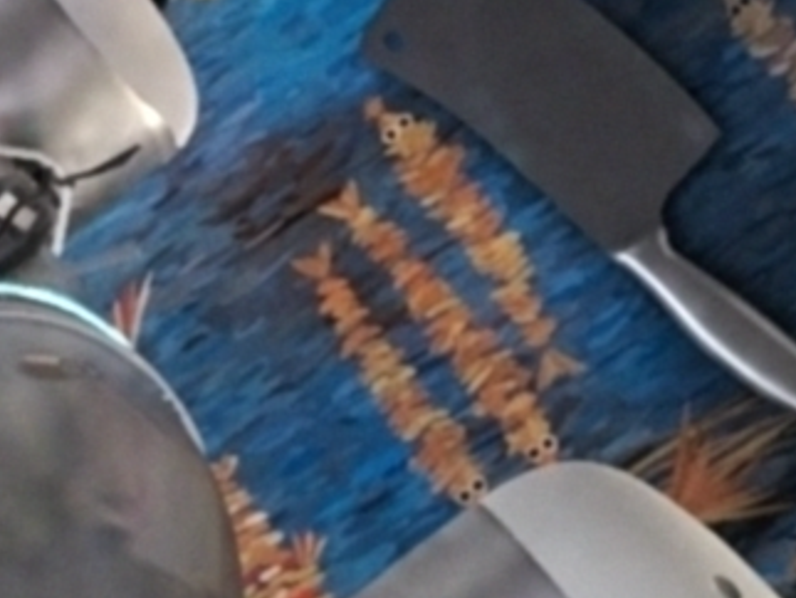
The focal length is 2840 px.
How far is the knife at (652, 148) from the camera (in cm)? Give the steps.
Actual size ~ 7.9 cm
Opposite edges: (583, 230), (693, 101)
Size in the image = sqrt((693 - 583)**2 + (230 - 101)**2) = 170 px
Distance = focal length * actual size / size in the image = 2840 * 7.9 / 170 = 132.0 cm
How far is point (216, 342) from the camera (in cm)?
131.2
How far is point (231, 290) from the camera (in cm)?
131.7
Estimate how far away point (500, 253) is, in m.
1.313
